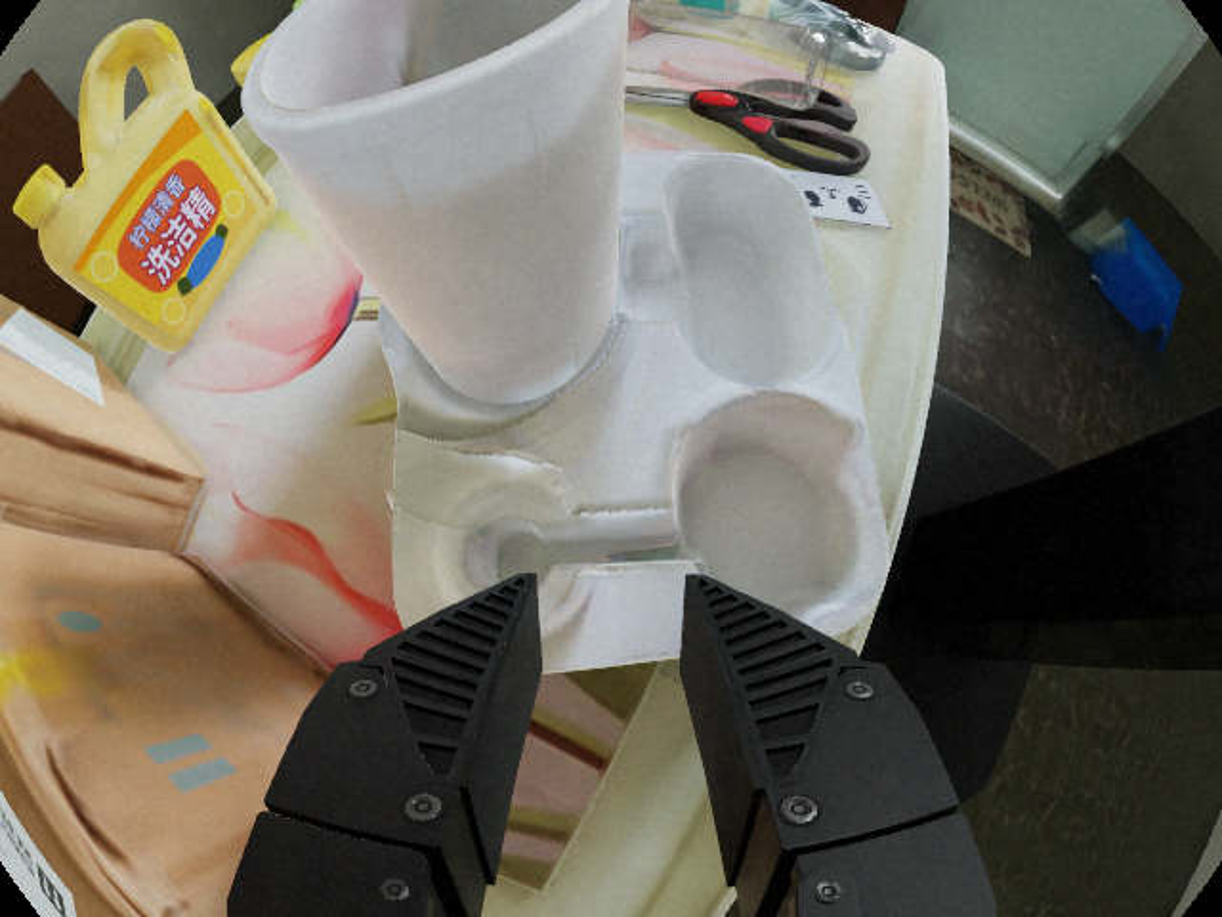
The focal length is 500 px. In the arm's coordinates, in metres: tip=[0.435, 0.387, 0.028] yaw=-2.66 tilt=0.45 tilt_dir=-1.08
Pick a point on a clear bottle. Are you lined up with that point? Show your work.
Clear bottle: at (795, 50)
Going straight down, the gripper lands at: (611, 615)
Gap right in the picture ~ 0.106 m
Gap up in the picture ~ 0.294 m
Picture right, in the arm's axes = (cos(yaw), sin(yaw)) = (cos(-2.66), sin(-2.66)) = (-0.886, -0.463)
Picture up, in the arm's axes = (-sin(yaw), cos(yaw)) = (0.463, -0.886)
Move = gap right * picture right + gap up * picture up = 0.106 * (-0.886, -0.463) + 0.294 * (0.463, -0.886) = (0.042, -0.310) m
Target = tip + move = (0.435, 0.387) + (0.042, -0.310) = (0.477, 0.077) m
Length of the move = sqrt(0.042**2 + (-0.310)**2) = 0.313 m
Lined up (within 0.02 m)? 0.313 >= 0.02, so no
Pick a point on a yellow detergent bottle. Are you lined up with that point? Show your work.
Yellow detergent bottle: at (119, 224)
Going straight down, the gripper lands at: (611, 615)
Gap right in the picture ~ -0.257 m
Gap up in the picture ~ 0.166 m
Picture right, in the arm's axes = (cos(yaw), sin(yaw)) = (cos(-2.66), sin(-2.66)) = (-0.886, -0.463)
Picture up, in the arm's axes = (-sin(yaw), cos(yaw)) = (0.463, -0.886)
Move = gap right * picture right + gap up * picture up = -0.257 * (-0.886, -0.463) + 0.166 * (0.463, -0.886) = (0.305, -0.028) m
Target = tip + move = (0.435, 0.387) + (0.305, -0.028) = (0.740, 0.359) m
Length of the move = sqrt(0.305**2 + (-0.028)**2) = 0.306 m
Lined up (within 0.02 m)? 0.306 >= 0.02, so no
